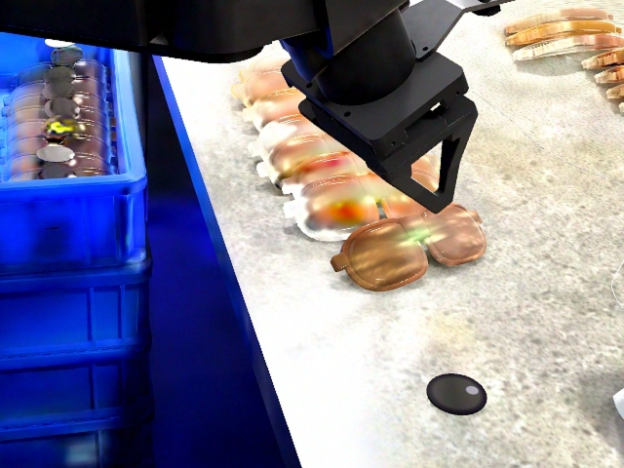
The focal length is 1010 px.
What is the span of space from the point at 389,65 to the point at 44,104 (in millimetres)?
600

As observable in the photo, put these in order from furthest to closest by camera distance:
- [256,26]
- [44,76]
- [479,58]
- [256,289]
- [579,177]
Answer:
[44,76], [479,58], [579,177], [256,289], [256,26]

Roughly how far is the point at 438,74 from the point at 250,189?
0.235 meters

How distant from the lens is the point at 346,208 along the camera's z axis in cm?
69.9

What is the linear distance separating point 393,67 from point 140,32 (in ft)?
0.449

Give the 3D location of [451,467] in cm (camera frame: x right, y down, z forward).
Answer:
(7.2, 12.0, 52.0)

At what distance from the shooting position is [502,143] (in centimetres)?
83.4

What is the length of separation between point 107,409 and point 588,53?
0.584 m

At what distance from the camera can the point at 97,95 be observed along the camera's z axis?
109.8 cm

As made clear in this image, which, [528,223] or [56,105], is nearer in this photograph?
[528,223]

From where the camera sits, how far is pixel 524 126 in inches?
34.05

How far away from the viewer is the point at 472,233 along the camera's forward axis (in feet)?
2.264

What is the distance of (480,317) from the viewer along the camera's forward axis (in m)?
0.630

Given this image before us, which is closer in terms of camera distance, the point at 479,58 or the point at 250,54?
the point at 250,54

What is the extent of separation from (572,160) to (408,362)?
1.006ft

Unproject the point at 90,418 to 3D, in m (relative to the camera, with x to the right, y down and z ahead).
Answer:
(-0.202, 0.169, 0.925)

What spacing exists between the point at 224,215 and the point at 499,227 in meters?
0.195

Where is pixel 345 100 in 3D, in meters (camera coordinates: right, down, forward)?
(0.018, -0.073, 0.554)

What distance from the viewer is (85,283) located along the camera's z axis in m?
0.837

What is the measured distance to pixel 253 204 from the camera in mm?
728

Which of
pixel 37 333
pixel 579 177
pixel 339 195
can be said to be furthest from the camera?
pixel 37 333

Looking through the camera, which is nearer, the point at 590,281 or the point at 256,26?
the point at 256,26

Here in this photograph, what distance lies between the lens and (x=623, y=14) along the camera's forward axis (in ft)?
3.681
